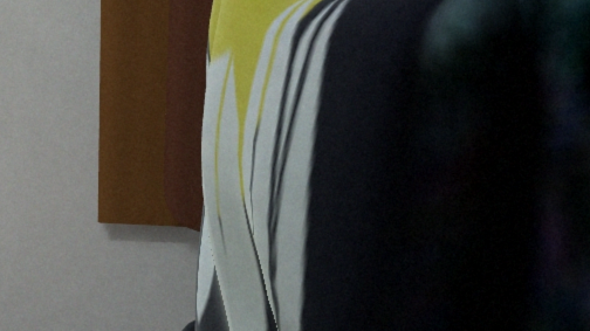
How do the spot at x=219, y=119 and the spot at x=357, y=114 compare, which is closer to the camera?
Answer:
spot at x=357, y=114
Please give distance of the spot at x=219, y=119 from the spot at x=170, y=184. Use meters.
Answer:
0.959
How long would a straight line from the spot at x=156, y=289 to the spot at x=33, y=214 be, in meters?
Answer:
0.199
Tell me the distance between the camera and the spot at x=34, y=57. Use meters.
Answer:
1.038
